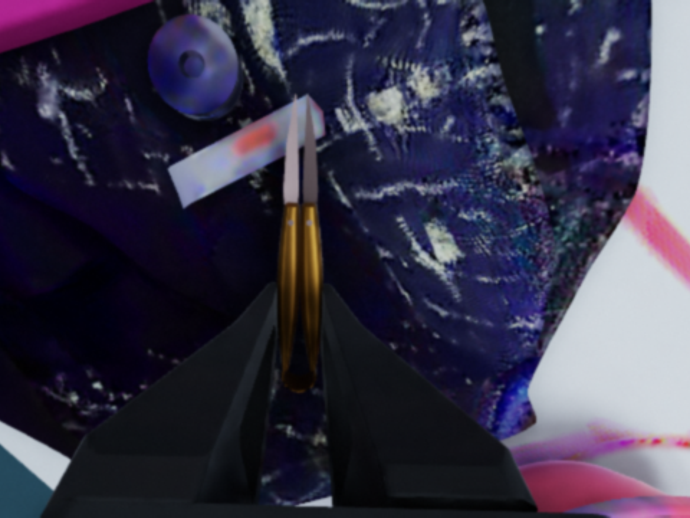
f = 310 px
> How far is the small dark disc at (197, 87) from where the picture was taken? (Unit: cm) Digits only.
9.0
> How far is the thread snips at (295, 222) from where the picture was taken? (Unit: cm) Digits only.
9.9
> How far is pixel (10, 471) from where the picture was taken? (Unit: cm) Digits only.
92.6
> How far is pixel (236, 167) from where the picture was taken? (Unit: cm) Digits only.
10.6
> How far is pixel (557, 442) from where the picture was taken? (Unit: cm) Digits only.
19.1
